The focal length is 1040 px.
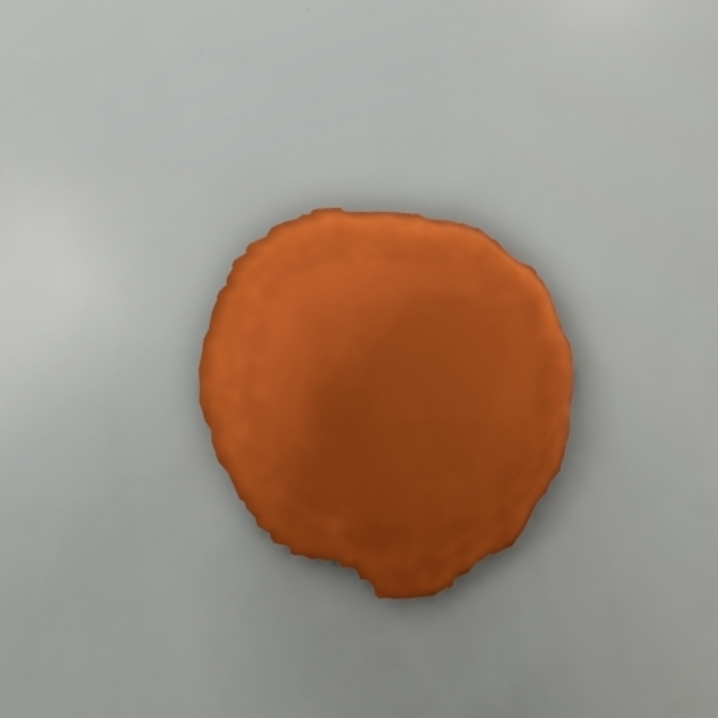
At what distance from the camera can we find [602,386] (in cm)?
12.6

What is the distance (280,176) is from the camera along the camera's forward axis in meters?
0.130

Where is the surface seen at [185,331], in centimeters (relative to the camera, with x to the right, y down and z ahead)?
(-2.1, -0.3, 12.8)

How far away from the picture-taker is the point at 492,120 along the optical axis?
0.429 feet

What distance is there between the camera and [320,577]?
0.404ft

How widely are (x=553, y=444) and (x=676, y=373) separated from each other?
0.060 ft

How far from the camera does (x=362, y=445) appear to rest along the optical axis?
121 millimetres

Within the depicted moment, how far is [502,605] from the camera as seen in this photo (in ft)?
0.402

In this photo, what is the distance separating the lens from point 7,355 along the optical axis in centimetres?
12.7

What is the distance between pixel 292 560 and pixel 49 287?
1.76 inches

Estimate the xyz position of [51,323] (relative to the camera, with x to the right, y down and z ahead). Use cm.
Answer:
(-3.8, -0.4, 12.8)

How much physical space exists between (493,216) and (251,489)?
4.5 centimetres

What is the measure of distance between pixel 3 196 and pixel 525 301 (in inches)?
2.58

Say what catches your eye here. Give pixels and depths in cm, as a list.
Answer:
- orange disc (380, 335): 12.2 cm

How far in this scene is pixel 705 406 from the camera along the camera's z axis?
4.94 inches
